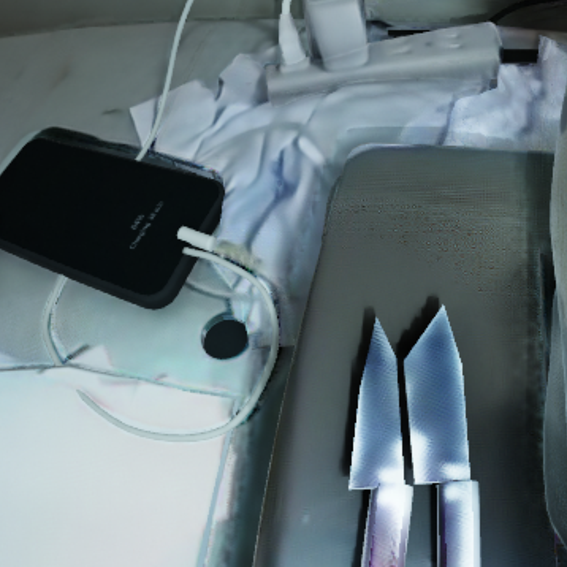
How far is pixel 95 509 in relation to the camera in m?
0.23

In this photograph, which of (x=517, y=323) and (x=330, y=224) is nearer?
(x=517, y=323)

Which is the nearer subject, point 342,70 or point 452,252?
point 452,252

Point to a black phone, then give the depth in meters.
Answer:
[84,190], 0.325 meters

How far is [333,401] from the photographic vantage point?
146mm

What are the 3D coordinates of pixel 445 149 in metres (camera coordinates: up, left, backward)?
(0.045, -0.054, -0.183)

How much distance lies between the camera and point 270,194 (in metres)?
0.28

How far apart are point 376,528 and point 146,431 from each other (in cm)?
15.4

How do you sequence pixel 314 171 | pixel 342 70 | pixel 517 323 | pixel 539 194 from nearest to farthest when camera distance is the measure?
1. pixel 517 323
2. pixel 539 194
3. pixel 314 171
4. pixel 342 70

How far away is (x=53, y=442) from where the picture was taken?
0.25 meters

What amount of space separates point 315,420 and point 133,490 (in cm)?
12.9

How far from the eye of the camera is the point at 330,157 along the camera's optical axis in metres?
0.26

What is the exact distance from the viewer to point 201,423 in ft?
0.81

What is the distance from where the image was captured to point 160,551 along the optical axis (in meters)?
0.22

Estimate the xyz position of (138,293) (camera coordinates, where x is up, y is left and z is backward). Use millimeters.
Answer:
(-6, 72, -281)

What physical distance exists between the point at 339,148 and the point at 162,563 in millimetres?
198

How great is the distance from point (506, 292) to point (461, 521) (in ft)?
0.23

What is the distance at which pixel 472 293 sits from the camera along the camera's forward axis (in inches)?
6.08
